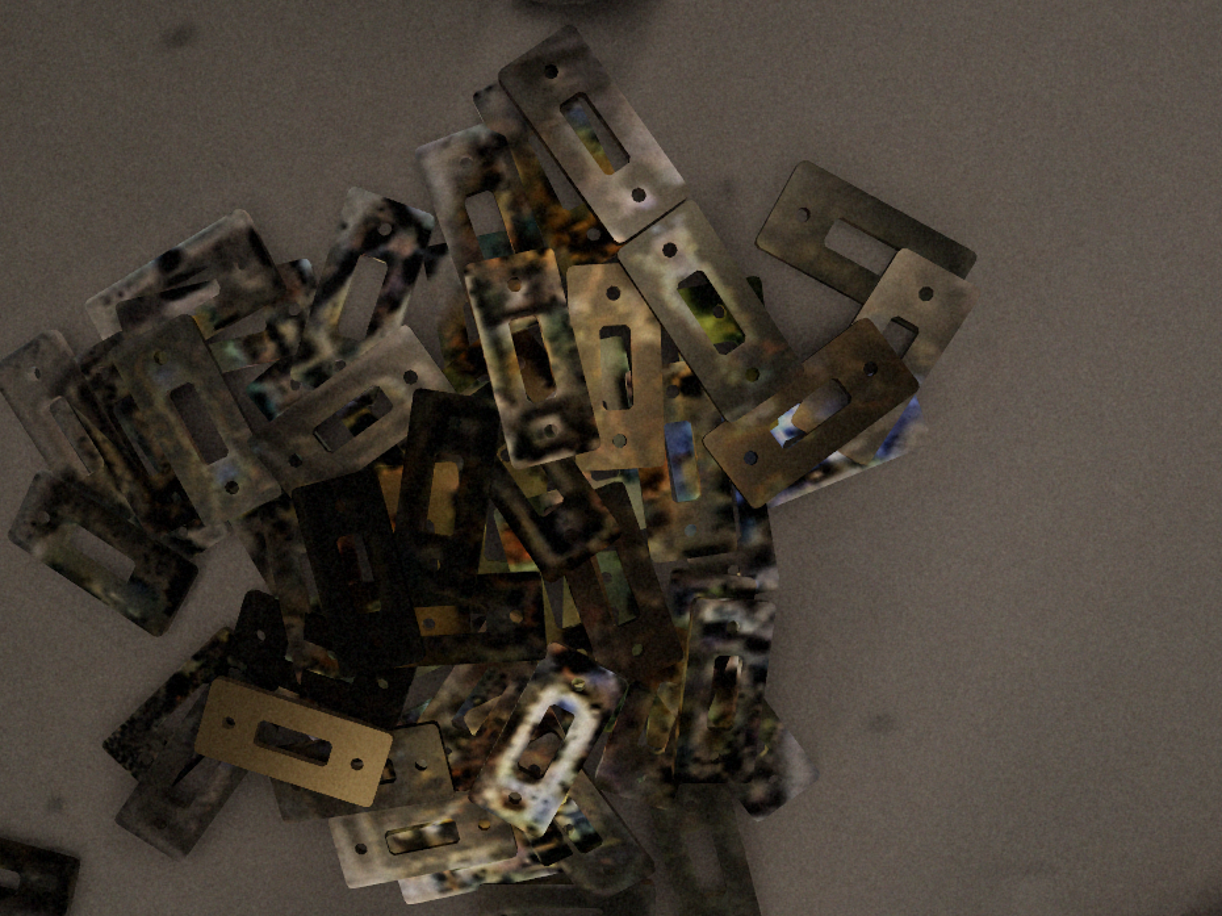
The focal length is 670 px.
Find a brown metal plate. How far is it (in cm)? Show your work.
Position in the image: (898, 380)
Endpoints: (726, 476), (894, 350)
Apparent span = √((894 − 726)² + (476 − 350)²) = 210 px
Real span ≈ 4.6 cm
Distance from the camera = focal length × real span ÷ apparent span = 670 × 4.6 ÷ 210 = 14.7 cm
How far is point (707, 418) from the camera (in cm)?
15.6
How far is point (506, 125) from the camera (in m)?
0.150
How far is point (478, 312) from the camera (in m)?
0.147
